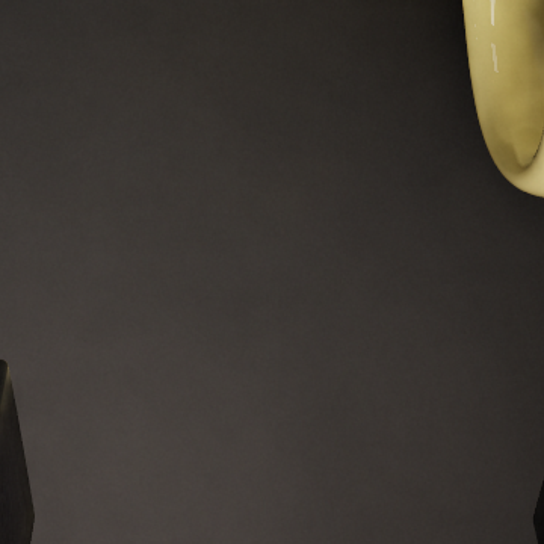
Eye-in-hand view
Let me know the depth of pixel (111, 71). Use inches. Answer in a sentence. It's about 8.9 inches away.
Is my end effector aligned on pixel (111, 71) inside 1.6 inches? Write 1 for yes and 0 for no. 0
